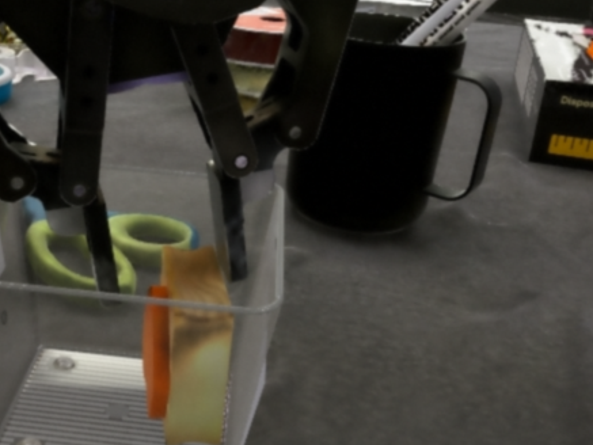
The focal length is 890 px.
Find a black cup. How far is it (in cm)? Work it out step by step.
Pixel: (394, 152)
Opposite edges: (364, 234), (423, 46)
Size in the image = sqrt((423 - 364)**2 + (234 - 46)**2) = 197 px
Actual size ~ 10.1 cm
Depth = focal length * actual size / size in the image = 890 * 10.1 / 197 = 45.6 cm
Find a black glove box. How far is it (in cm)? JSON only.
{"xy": [559, 91], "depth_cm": 58.7}
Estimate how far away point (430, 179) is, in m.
0.472
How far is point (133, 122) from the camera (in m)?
0.635
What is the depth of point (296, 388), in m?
0.340
